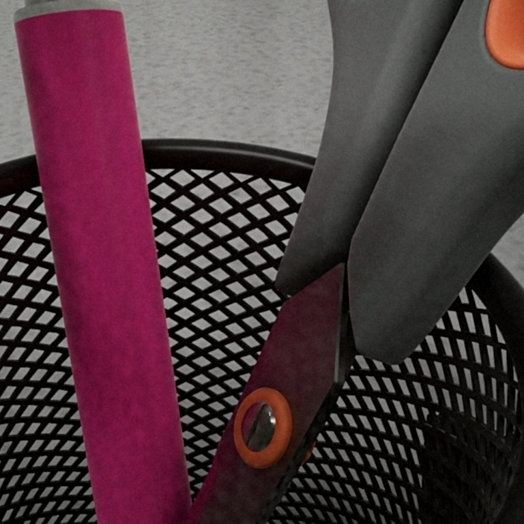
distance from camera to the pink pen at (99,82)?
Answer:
10.3 centimetres
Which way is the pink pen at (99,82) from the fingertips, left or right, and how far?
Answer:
0.8 centimetres left
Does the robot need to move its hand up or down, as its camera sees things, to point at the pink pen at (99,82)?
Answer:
Up
